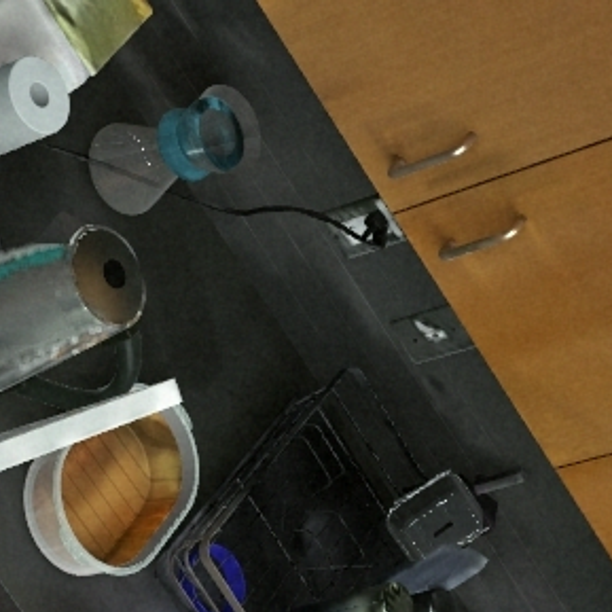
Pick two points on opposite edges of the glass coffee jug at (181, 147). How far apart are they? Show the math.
True size ≈ 20.9 cm
Edges: (93, 181), (255, 119)
Size in pixels = √((255 − 93)² + (181 − 119)²) = 173 px
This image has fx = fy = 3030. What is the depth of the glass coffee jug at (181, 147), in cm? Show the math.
Distance from the camera = focal length × true size ÷ size in pixels = 3030 × 20.9 ÷ 173 = 366.1 cm
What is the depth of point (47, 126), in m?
3.35
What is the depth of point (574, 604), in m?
3.89
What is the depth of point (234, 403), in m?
3.75
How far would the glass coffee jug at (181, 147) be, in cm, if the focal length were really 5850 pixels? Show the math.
Distance from the camera = focal length × true size ÷ size in pixels = 5850 × 20.9 ÷ 173 = 706.7 cm
